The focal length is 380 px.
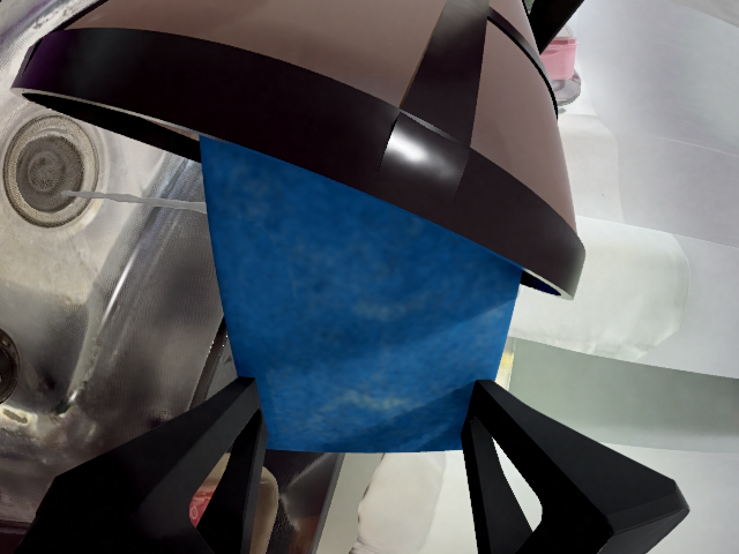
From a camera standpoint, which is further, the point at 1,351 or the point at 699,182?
the point at 699,182

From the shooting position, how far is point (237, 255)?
3.24 inches

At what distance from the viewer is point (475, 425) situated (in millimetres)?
104

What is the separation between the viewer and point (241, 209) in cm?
7.7

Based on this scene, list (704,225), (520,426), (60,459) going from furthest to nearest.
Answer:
1. (704,225)
2. (60,459)
3. (520,426)

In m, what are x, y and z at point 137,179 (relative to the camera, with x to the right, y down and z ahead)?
(-0.286, -0.121, 0.406)

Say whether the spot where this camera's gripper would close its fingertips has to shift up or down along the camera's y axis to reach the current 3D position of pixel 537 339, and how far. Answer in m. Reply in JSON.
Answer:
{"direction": "down", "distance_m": 0.032}

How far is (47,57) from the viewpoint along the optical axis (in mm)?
24

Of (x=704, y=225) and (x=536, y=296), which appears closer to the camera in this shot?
(x=536, y=296)

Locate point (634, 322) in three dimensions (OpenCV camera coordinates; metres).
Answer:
(0.277, 0.048, 0.334)

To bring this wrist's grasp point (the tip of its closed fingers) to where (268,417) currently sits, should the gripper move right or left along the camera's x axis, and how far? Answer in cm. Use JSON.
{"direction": "left", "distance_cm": 2.9}

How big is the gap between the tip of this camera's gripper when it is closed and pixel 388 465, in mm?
193

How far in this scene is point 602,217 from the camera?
47.4 centimetres

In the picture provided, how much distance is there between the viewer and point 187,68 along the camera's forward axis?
22 mm

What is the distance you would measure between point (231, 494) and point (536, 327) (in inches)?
13.60

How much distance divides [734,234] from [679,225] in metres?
0.111

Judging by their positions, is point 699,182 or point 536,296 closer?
point 536,296

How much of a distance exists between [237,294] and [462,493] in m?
0.265

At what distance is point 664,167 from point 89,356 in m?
0.830

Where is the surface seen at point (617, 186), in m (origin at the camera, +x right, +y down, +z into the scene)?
(0.372, -0.136, 0.484)

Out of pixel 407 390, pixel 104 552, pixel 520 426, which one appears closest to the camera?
pixel 104 552

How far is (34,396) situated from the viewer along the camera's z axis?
28.6cm

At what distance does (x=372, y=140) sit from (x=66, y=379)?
1.554ft

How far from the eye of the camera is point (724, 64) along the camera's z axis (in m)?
0.500

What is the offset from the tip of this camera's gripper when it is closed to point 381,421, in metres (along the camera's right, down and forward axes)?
(0.005, 0.010, -0.010)

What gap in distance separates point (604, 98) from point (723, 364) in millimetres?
520

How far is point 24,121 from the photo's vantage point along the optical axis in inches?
9.79
